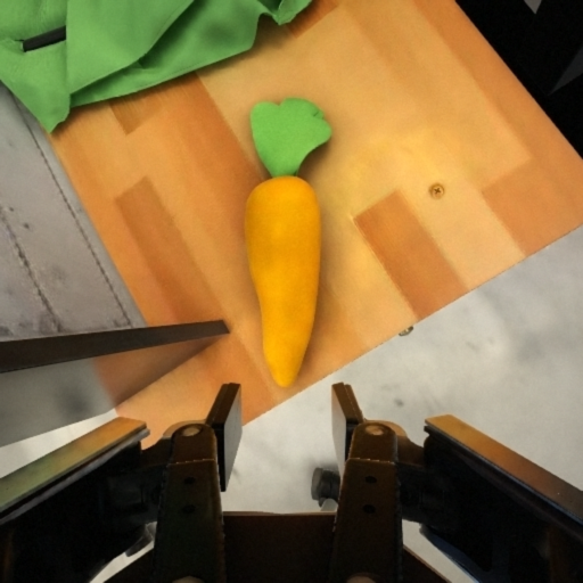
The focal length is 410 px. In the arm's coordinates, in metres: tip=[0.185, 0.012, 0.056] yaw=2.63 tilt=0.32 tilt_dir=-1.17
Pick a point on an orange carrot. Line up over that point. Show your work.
Orange carrot: pixel (279, 245)
Where the gripper would land: (319, 377)
Gap right in the image ≈ -0.013 m
Gap up in the image ≈ 0.067 m
Image right, in the arm's axes = (cos(yaw), sin(yaw)) = (cos(2.63), sin(2.63)) = (-0.872, 0.490)
Image up, in the arm's axes = (-sin(yaw), cos(yaw)) = (-0.490, -0.872)
Move = gap right × image right + gap up × image up = -0.013 × (-0.872, 0.490) + 0.067 × (-0.490, -0.872) = (-0.021, -0.065) m
New position = tip + move = (0.185, 0.012) + (-0.021, -0.065) = (0.164, -0.053) m
Length of the move = √((-0.021)² + (-0.065)²) = 0.068 m
Lined up before the move (within 0.02 m)? 0.068 ≥ 0.02, so no
